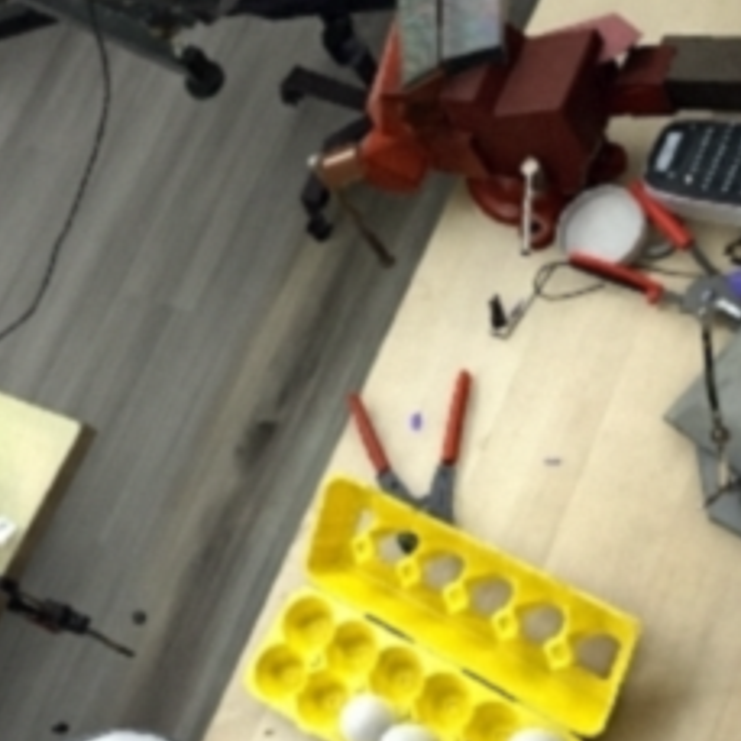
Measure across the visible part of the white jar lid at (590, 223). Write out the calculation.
Physical size ≈ 8.2 cm
Edge pixels: (559, 220), (646, 230)
Apparent size = √((646 − 559)² + (230 − 220)²) = 88 px
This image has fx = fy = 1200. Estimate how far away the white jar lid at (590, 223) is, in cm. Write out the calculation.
Distance = focal length × physical size / apparent size = 1200 × 8.2 / 88 = 111.8 cm
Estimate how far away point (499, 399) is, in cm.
106.6
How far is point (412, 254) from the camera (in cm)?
230.0
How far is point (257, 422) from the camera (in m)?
2.282
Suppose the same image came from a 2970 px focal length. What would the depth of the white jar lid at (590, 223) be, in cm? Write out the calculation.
Distance = focal length × physical size / apparent size = 2970 × 8.2 / 88 = 276.7 cm
